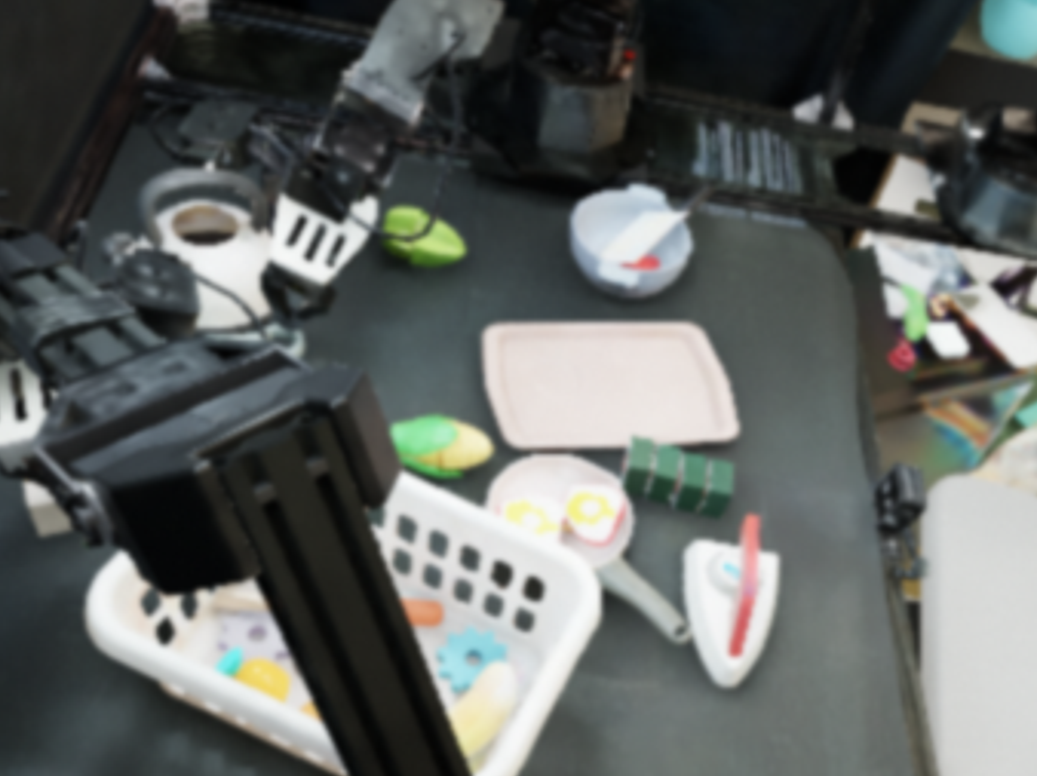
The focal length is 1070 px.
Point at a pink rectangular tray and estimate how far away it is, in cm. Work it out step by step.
Position in the image: (596, 372)
Endpoints: (484, 384), (729, 384)
Span in pixels = 729 − 484 = 245 px
Physical span ≈ 22.8 cm
Depth = focal length × physical span / span in pixels = 1070 × 22.8 / 245 = 99.6 cm
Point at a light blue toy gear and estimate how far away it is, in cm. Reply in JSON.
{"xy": [455, 673], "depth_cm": 76.3}
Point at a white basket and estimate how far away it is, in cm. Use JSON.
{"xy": [513, 544], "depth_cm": 72.9}
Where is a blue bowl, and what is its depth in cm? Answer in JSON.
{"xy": [587, 222], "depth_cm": 107.7}
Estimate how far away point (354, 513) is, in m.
0.38
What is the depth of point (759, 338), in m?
1.08
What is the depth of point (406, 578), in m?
0.79
